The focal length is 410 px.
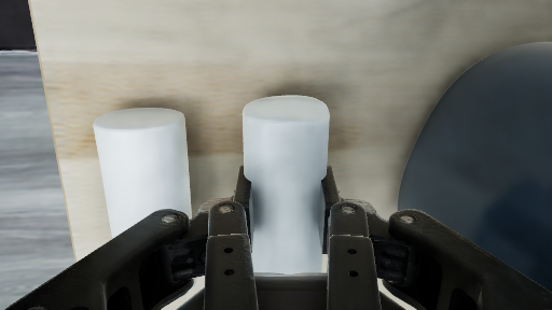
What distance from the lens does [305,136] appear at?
0.493ft

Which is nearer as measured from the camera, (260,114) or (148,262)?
(148,262)

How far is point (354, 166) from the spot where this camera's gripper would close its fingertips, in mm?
41

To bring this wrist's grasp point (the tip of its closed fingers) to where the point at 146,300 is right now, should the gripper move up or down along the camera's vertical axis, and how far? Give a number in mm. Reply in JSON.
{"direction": "down", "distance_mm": 33}

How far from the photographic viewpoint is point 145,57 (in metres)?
0.17

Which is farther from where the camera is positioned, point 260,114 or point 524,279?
point 260,114

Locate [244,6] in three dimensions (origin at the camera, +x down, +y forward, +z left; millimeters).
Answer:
(-61, 169, 13)

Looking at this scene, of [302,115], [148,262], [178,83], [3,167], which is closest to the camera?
[148,262]

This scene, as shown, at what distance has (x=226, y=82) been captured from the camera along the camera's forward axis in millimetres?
179

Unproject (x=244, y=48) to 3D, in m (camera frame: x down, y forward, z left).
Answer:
(-0.045, 0.175, 0.014)

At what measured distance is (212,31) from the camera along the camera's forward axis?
170 millimetres

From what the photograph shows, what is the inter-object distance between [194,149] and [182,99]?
0.02m

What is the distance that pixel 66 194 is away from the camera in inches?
7.33

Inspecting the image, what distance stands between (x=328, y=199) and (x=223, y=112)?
0.07 m

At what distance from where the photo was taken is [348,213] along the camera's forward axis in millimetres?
134

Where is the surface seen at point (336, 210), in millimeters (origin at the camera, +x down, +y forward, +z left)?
(18, 136, -20)

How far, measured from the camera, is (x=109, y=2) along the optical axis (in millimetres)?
160

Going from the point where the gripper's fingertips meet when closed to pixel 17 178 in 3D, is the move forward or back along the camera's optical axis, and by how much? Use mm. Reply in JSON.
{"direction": "forward", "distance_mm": 860}

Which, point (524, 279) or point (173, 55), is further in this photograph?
point (173, 55)

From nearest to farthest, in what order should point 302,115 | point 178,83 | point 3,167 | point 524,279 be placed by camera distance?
point 524,279, point 302,115, point 178,83, point 3,167

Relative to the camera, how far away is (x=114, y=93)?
0.568 feet

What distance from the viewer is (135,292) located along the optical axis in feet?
0.39

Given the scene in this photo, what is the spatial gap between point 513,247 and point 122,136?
0.14m

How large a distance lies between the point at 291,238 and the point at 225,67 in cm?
7.8

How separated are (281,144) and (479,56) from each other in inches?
4.38

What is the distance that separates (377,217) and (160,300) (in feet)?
0.25

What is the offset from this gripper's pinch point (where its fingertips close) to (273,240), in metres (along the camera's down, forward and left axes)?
(0.022, -0.017, 0.005)
